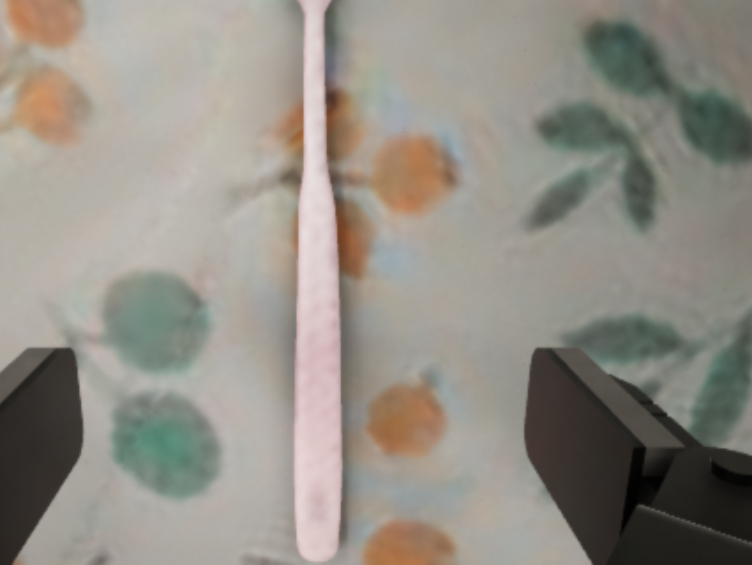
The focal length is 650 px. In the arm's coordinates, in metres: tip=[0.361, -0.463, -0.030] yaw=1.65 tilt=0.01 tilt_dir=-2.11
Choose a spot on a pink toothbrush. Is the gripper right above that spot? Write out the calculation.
Pink toothbrush: pixel (315, 193)
Going straight down, the gripper lands at: (306, 302)
Error right in the picture ≈ 0.002 m
Error up in the picture ≈ 0.029 m
Picture right, in the arm's axes = (cos(yaw), sin(yaw)) = (cos(1.65), sin(1.65)) = (-0.079, 0.997)
Picture up, in the arm's axes = (-sin(yaw), cos(yaw)) = (-0.997, -0.079)
Move = error right × picture right + error up × picture up = 0.002 × (-0.079, 0.997) + 0.029 × (-0.997, -0.079) = (-0.029, 0.000) m
New position = tip + move = (0.361, -0.463) + (-0.029, 0.000) = (0.332, -0.463) m
Length of the move = √((-0.029)² + 0.000²) = 0.029 m
Lined up (within 0.02 m)? 0.029 ≥ 0.02, so no
